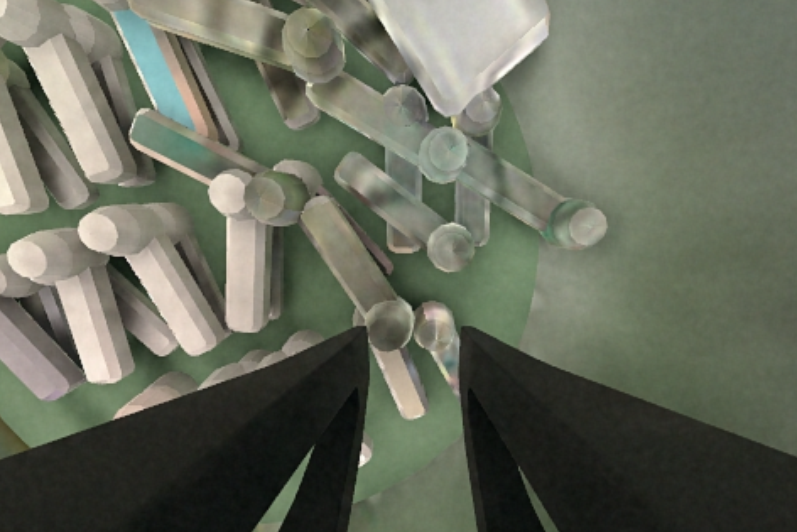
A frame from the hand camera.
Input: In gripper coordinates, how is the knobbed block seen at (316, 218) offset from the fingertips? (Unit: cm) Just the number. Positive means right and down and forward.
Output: [-2.6, -2.7, 2.1]
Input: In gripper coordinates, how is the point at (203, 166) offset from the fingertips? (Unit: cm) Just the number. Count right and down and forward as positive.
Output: [-5.5, -4.1, 2.3]
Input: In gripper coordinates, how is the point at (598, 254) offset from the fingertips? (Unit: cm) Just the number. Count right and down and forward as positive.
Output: [5.5, -1.5, 2.7]
